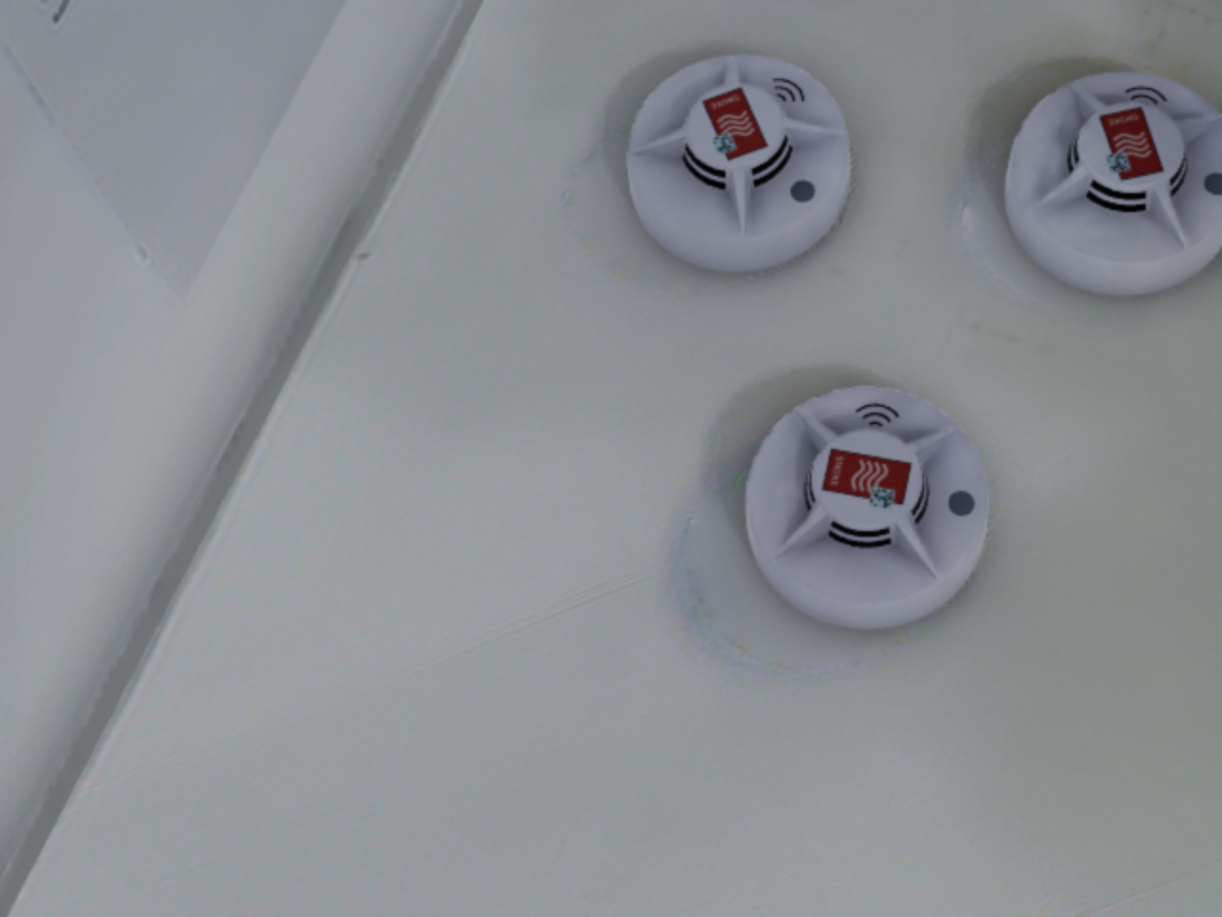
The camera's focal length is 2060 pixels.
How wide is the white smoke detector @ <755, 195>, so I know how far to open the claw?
9.5 cm
